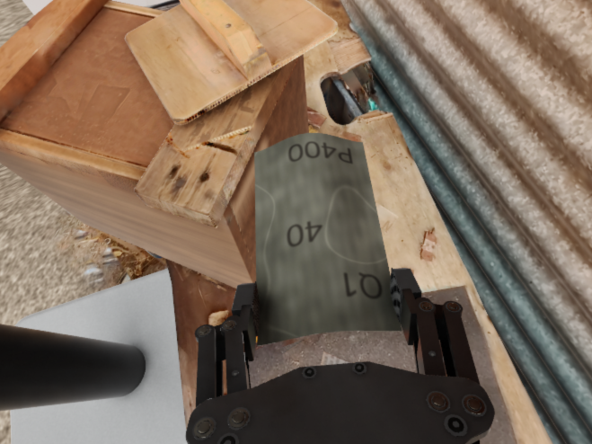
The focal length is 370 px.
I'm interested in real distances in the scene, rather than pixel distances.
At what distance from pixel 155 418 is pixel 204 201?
938 millimetres

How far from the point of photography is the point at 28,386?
62.4 centimetres

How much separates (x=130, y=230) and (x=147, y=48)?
0.644 feet

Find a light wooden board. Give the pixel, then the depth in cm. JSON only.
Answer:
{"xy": [244, 47], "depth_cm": 26.0}

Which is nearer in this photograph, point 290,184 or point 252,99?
point 290,184

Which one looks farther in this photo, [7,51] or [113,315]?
[113,315]

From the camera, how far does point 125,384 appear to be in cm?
93.5

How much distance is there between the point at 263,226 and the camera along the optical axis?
0.651 ft

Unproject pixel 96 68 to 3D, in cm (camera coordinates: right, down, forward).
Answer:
(-18.0, -13.8, 33.9)

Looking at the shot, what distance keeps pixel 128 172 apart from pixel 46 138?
3.18 inches

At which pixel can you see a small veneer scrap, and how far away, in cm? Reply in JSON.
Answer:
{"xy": [428, 246], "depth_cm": 47.5}

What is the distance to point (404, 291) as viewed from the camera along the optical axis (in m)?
0.156

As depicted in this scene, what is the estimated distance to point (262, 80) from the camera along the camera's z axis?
291 mm

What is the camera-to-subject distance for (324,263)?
0.570 ft

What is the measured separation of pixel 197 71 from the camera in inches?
11.50

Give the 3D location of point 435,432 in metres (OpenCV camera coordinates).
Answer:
(0.039, 0.058, 0.104)

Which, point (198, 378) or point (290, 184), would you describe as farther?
point (290, 184)

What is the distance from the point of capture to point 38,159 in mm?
321

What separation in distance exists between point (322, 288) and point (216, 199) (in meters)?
0.113
